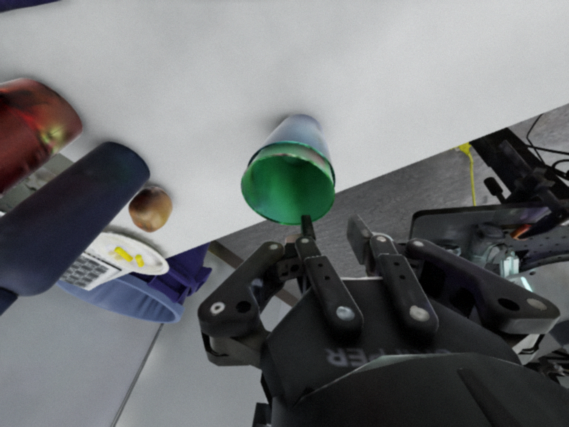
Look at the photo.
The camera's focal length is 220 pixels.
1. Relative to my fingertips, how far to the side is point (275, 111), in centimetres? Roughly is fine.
4 to the left
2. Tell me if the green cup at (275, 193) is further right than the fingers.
No.
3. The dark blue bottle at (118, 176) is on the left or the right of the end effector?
left
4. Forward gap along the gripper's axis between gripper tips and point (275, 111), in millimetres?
101
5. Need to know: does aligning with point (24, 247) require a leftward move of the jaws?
Yes.
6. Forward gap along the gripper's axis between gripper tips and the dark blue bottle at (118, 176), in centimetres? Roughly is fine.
12
